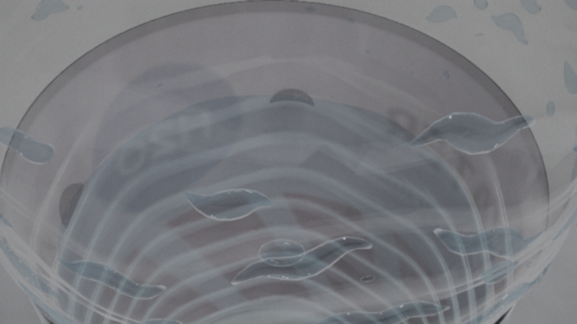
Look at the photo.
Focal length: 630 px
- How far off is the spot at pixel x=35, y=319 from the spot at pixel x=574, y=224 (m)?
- That's roughly 0.190 meters.
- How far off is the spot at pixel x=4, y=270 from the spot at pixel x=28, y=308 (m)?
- That's roughly 0.019 meters.
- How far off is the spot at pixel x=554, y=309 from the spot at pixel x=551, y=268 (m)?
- That's roughly 0.016 meters.
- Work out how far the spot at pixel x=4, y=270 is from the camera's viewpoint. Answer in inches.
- I'd estimate 8.4 inches.
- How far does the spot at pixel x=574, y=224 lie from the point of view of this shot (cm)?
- About 23.2 centimeters from the camera.
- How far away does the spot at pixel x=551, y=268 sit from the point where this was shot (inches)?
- 8.6 inches, roughly.
